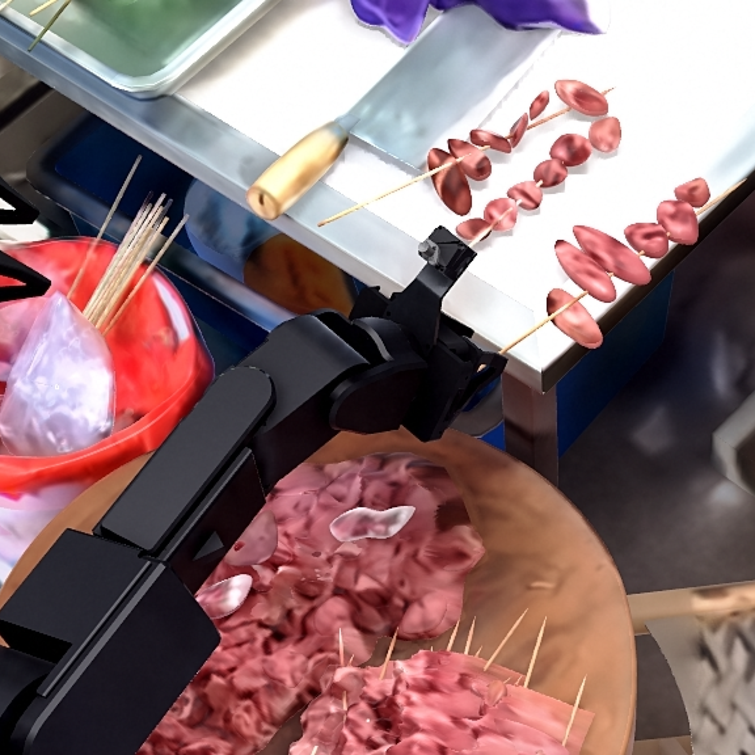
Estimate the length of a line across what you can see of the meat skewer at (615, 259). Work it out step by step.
Actual size ≈ 6.7 cm
Edge pixels: (578, 224), (642, 284)
Apparent size = √((642 - 578)² + (284 - 224)²) = 88 px
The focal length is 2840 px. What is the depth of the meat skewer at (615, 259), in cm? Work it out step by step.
Distance = focal length · actual size / apparent size = 2840 · 6.7 / 88 = 216.2 cm
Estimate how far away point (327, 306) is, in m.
2.648
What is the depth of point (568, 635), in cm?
206.6
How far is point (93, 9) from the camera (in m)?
2.279
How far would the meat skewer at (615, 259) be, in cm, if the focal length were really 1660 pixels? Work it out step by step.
Distance = focal length · actual size / apparent size = 1660 · 6.7 / 88 = 126.4 cm
